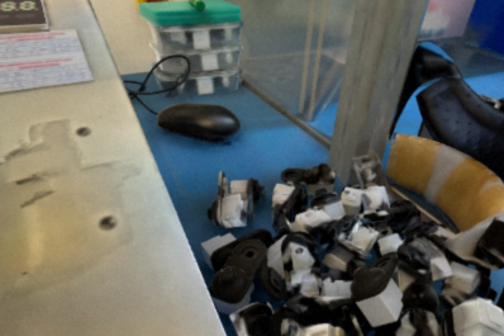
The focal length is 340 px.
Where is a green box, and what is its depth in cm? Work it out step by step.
Position in the image: (161, 10)
Opposite edges: (140, 15), (240, 9)
Span in the image = sqrt((240 - 140)^2 + (15 - 9)^2) = 100 px
True span: about 14.5 cm
Distance from the camera = focal length * true span / span in the image = 340 * 14.5 / 100 = 49.3 cm
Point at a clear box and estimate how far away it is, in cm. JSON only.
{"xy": [223, 61], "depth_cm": 53.4}
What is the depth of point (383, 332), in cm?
21.2
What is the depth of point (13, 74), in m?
0.134
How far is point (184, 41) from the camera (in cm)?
49.0
